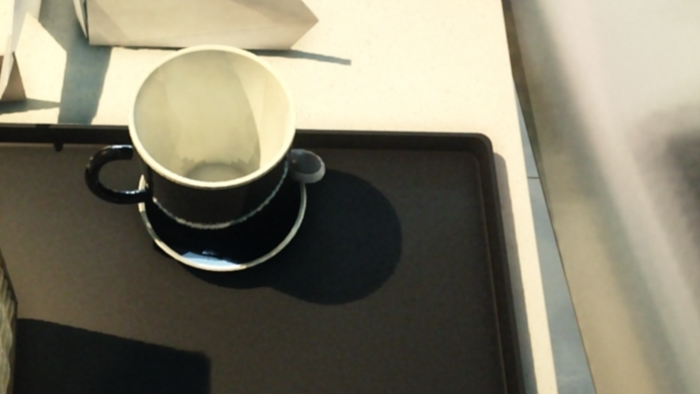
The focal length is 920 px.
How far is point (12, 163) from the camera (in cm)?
56.6
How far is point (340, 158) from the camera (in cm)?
59.1
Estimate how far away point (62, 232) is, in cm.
54.9
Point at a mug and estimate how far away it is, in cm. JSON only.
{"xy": [231, 171], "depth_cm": 56.7}
